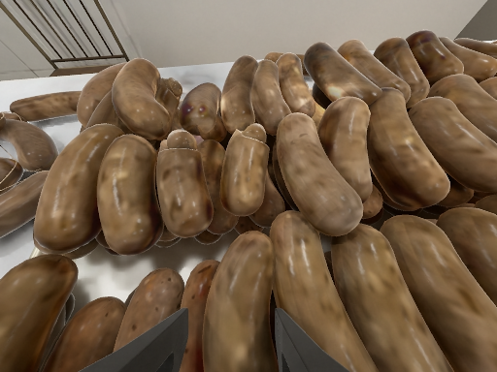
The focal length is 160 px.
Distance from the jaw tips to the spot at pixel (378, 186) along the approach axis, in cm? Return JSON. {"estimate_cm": 6.8}
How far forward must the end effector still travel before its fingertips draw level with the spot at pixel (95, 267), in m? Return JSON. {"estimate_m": 0.077}
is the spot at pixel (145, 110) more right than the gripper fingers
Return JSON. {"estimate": false}
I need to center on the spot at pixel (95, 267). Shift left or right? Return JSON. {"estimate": "left"}
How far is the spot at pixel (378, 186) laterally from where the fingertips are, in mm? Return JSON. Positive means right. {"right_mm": 121}
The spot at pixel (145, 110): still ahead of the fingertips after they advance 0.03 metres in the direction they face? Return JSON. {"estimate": true}
